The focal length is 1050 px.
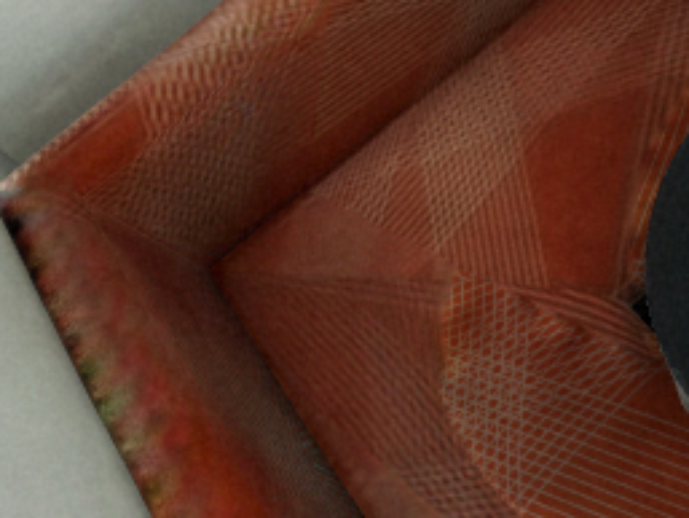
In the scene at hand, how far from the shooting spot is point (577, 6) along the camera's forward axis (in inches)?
68.00

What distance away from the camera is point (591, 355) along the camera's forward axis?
150.9 cm

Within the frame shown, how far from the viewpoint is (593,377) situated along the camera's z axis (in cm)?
149.6

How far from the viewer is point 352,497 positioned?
1558 millimetres

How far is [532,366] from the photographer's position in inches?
60.40

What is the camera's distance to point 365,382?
5.308ft

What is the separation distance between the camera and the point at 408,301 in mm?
1643

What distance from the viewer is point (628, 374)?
1480mm

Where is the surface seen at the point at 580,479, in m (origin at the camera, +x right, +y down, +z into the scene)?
(0.327, 0.304, 1.451)

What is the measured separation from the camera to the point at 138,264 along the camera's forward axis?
1556 millimetres
